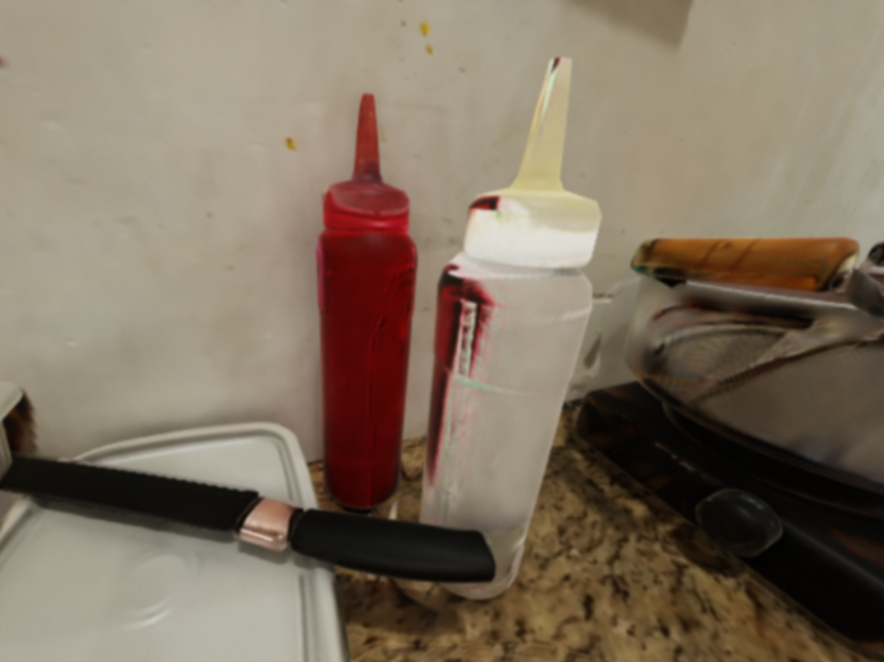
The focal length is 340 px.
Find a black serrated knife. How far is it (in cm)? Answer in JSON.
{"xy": [375, 545], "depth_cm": 14.6}
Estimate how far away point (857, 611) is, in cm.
17.6
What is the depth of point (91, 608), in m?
0.132
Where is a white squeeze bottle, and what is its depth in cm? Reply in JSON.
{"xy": [521, 330], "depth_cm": 12.0}
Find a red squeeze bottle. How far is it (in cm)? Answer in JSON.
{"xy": [353, 266], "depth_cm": 16.9}
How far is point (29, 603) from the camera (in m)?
0.132
